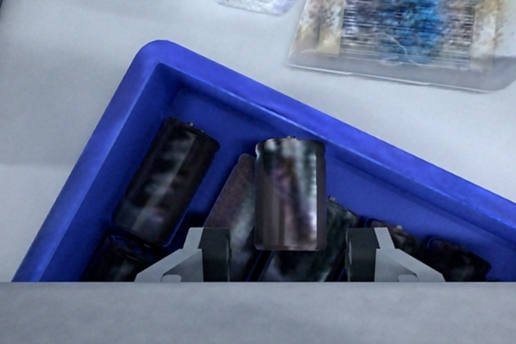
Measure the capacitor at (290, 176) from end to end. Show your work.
Actual size ≈ 4.1 cm
Endpoints: (290, 135), (290, 250)
Size in pixels = 250 − 135 = 115 px
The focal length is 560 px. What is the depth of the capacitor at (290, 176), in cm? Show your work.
Distance = focal length × actual size / size in pixels = 560 × 4.1 / 115 = 20.0 cm
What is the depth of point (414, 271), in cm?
17.1
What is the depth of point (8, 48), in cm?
27.2
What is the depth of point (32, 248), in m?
0.20
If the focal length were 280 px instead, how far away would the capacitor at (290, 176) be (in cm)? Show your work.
Distance = focal length × actual size / size in pixels = 280 × 4.1 / 115 = 10.0 cm
